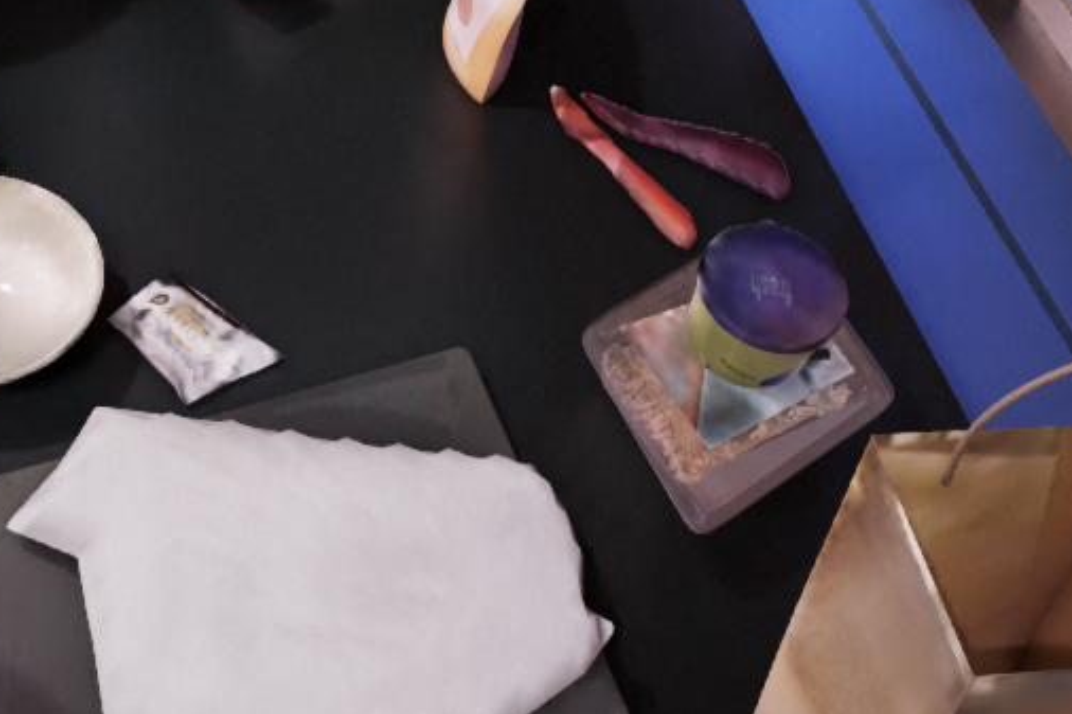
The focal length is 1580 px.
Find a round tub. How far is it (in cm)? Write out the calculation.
Pixel: (763, 272)
Edge pixels: (708, 245), (836, 330)
Span in the image = √((836 − 708)² + (330 − 245)²) = 154 px
Real span ≈ 9.3 cm
Distance = focal length × real span ÷ span in the image = 1580 × 9.3 ÷ 154 = 95.4 cm
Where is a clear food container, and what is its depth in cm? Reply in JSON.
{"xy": [681, 437], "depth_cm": 98.4}
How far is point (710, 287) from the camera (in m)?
0.980
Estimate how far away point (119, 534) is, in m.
0.928
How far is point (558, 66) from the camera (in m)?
1.263
